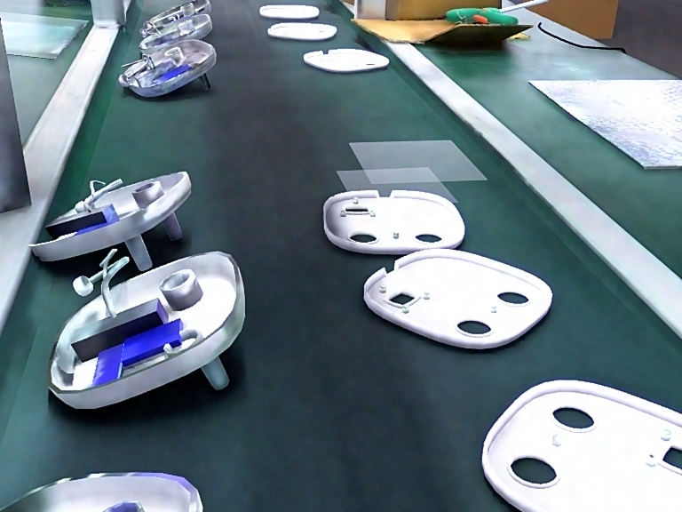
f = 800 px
Query: Q: distance between the spot at (349, 244) and the silver foil mat @ (652, 115), in millimetres? Number only.
Result: 460
Query: Between the spot at (169, 372) and the spot at (268, 268), what's the distance, in millimetres? Number only.
Result: 184
Query: So how far is the spot at (110, 70) from the spot at (167, 140), in millimetres? Number only.
Result: 281
Query: what is distance of the spot at (110, 70) to the camera
Measure in millimetres. Number only.
Result: 1038
Query: How far back from the lens is the spot at (167, 140), in millimetres? Number only.
Result: 817
Query: Where along the depth axis is the spot at (393, 310), counting from the camera, in millimetres? Number only.
Result: 509
Query: Looking at this photo, is the silver foil mat @ (652, 115) or the spot at (268, 268) farther from where the picture was taken?
Result: silver foil mat @ (652, 115)
